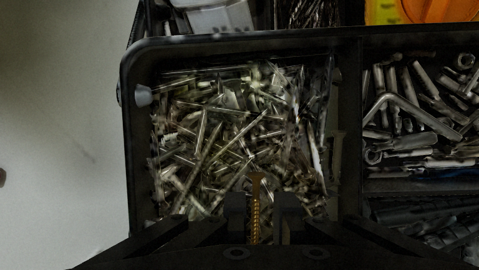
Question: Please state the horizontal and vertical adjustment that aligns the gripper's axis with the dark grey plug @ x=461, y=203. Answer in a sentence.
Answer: To face the dark grey plug @ x=461, y=203 head-on, the hand should translate 7.8 centimeters to the right and 0.1 centimeters up.

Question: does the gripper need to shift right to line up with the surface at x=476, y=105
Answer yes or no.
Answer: Yes.

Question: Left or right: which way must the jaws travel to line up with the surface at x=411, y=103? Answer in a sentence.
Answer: To grasp the surface at x=411, y=103, the jaws have to slide right.

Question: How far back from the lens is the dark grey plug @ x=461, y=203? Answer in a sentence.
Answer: The camera is separated from the dark grey plug @ x=461, y=203 by 12.6 centimeters.

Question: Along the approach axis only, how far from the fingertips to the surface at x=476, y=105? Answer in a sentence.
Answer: Moving straight along its axis, the tool tip reaches the level of the surface at x=476, y=105 after 2.0 centimeters.

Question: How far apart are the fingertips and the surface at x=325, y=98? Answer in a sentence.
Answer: The Euclidean distance from the gripper fingertips to the surface at x=325, y=98 is 4.9 centimeters.

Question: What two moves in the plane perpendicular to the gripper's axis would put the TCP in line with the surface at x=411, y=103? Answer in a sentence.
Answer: It's 5.9 centimeters to the right and 3.9 centimeters up in the gripper's frame.

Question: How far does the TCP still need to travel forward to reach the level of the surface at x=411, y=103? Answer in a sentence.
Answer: Ignoring sideways offset, the surface at x=411, y=103 is ahead of the fingertips along the gripper's axis by 1.2 centimeters.

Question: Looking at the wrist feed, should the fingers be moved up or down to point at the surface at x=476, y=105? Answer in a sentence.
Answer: In the wrist camera image, pointing straight at the surface at x=476, y=105 requires the gripper to move up.

